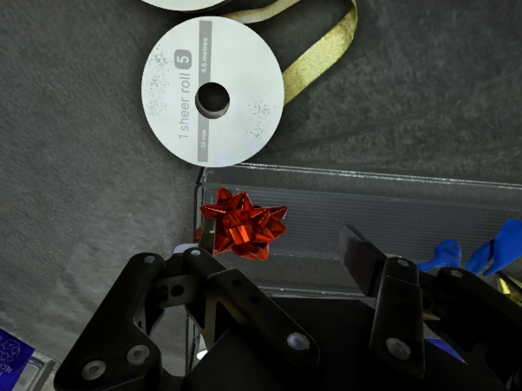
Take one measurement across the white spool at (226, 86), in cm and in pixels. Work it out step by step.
Actual size ≈ 12.0 cm
Endpoints: (144, 112), (345, 51)
Size in the image = √((345 - 144)² + (112 - 51)²) = 210 px
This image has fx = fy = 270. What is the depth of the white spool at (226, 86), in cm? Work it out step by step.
Depth = focal length × actual size / size in the image = 270 × 12.0 / 210 = 15.4 cm
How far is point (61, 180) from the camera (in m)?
0.21
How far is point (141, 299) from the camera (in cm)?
8.8
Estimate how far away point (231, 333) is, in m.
0.08
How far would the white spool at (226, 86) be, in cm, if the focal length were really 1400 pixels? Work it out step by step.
Depth = focal length × actual size / size in the image = 1400 × 12.0 / 210 = 80.0 cm
